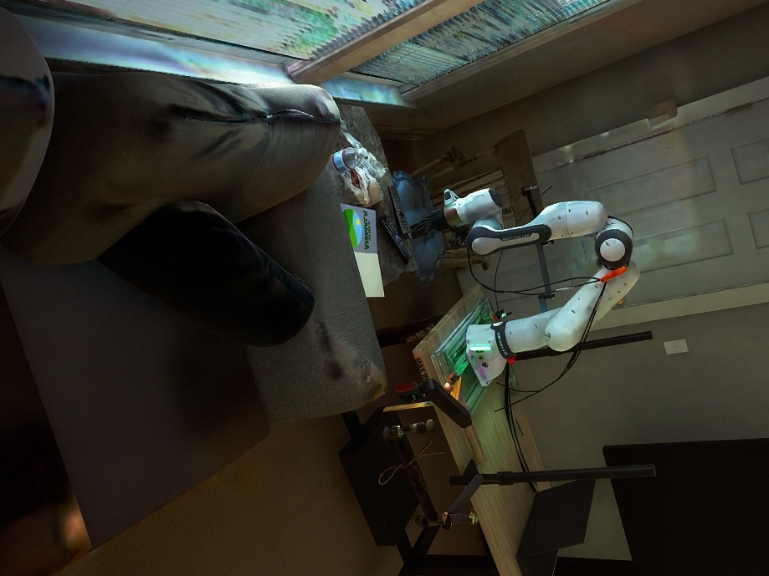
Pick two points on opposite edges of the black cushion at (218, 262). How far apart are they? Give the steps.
Real size ≈ 23.8 cm
Edges: (183, 316), (240, 230)
Apparent size = sqrt((240 - 183)^2 + (316 - 230)^2) = 103 px
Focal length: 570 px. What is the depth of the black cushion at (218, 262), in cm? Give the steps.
Distance from the camera = focal length * real size / apparent size = 570 * 23.8 / 103 = 131.7 cm
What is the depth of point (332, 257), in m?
1.549
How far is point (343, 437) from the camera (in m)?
2.521
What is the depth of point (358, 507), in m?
2.502
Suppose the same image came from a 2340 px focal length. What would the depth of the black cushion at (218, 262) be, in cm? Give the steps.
Distance from the camera = focal length * real size / apparent size = 2340 * 23.8 / 103 = 540.7 cm
